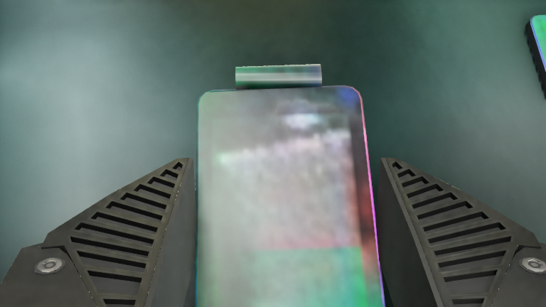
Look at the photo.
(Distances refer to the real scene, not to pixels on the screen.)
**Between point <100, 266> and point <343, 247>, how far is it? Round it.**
7 cm

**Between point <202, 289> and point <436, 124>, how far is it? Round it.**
13 cm

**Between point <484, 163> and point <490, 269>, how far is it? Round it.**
13 cm

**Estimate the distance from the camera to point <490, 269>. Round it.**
11 cm

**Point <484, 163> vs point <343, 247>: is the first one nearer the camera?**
no

